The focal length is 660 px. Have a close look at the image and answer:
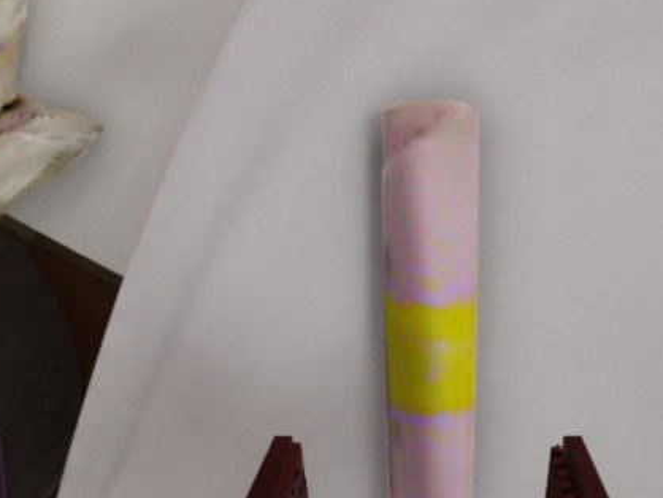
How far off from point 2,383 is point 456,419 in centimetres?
71.5

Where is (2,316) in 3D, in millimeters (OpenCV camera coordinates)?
(-440, 79, 798)

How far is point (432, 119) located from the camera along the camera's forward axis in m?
0.194

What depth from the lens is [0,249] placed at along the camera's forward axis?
0.894 m

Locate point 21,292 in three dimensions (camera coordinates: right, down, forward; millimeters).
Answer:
(-445, 53, 870)

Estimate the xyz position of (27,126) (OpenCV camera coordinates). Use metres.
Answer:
(-0.213, -0.088, 0.423)

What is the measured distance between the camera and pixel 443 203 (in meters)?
0.198

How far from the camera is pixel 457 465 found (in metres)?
0.211

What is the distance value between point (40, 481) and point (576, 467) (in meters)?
0.923

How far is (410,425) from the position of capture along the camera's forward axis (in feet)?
0.688

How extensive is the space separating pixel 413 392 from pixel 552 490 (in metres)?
0.088

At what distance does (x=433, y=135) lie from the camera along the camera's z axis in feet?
0.640

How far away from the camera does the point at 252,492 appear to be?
11.7cm

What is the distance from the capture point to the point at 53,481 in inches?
36.10

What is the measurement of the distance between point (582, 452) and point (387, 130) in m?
0.119

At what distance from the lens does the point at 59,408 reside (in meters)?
0.890
